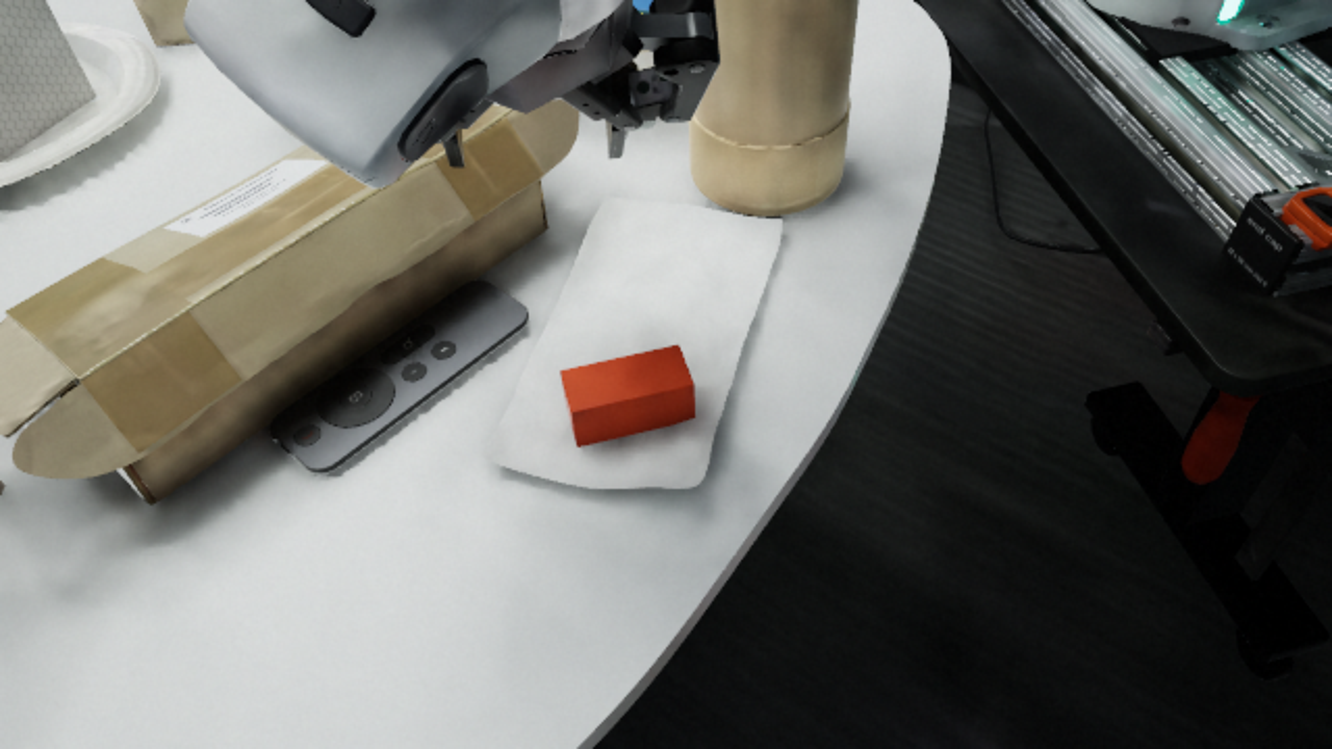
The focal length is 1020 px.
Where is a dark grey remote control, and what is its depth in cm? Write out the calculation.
Location: (352, 398)
Endpoints: (289, 455), (504, 293)
Span in pixels = sqrt((504 - 289)^2 + (455 - 293)^2) = 269 px
Physical span: about 14.0 cm
Depth = focal length * physical span / span in pixels = 1020 * 14.0 / 269 = 53.1 cm
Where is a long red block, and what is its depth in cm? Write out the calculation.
Location: (608, 394)
Endpoints: (566, 409), (692, 380)
Span in pixels = sqrt((692 - 566)^2 + (409 - 380)^2) = 129 px
Physical span: about 6.0 cm
Depth = focal length * physical span / span in pixels = 1020 * 6.0 / 129 = 47.4 cm
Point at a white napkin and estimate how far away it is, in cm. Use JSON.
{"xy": [694, 256], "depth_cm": 57.7}
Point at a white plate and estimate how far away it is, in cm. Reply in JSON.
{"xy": [130, 90], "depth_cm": 68.7}
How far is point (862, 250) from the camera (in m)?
0.580
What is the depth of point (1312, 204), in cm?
51.8
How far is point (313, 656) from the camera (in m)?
0.427
